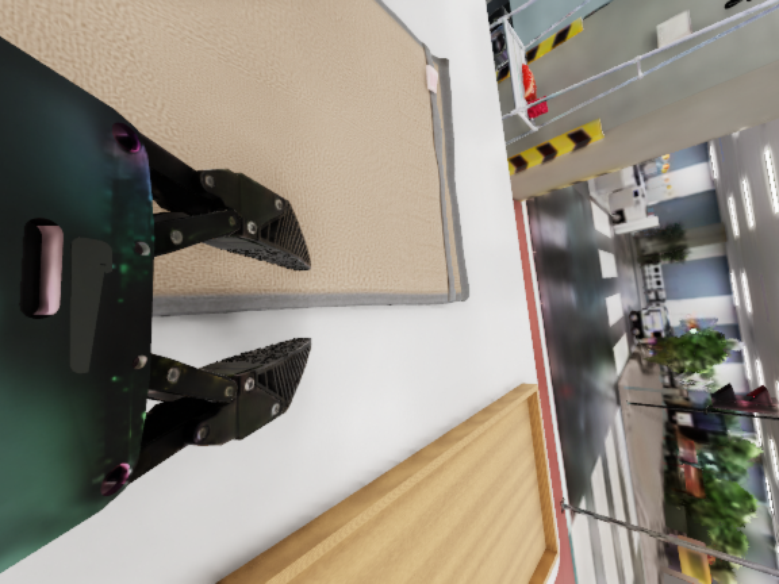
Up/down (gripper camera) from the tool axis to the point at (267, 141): up
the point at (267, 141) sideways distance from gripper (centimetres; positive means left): 3.3
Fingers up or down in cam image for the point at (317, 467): down
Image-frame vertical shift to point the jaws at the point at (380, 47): up
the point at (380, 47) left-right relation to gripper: right
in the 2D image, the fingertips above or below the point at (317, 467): above
